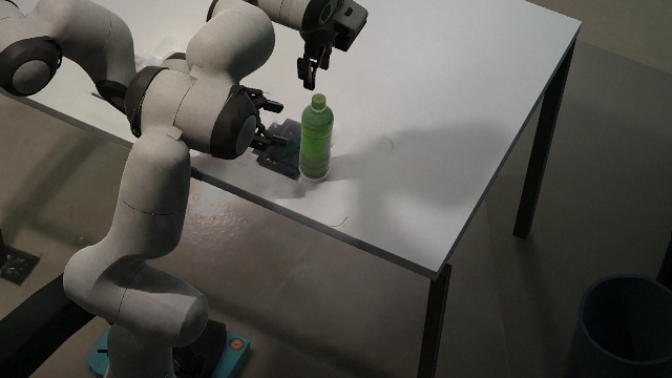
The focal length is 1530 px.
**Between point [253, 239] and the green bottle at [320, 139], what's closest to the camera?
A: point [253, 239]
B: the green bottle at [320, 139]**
B

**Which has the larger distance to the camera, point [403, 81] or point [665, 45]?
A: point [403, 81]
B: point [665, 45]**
B

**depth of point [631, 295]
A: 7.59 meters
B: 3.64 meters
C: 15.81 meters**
B

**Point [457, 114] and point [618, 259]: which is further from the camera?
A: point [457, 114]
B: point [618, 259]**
B

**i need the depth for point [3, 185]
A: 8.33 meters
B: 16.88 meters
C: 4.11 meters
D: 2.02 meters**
C

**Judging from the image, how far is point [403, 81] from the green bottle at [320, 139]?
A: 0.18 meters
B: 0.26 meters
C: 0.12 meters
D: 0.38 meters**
D

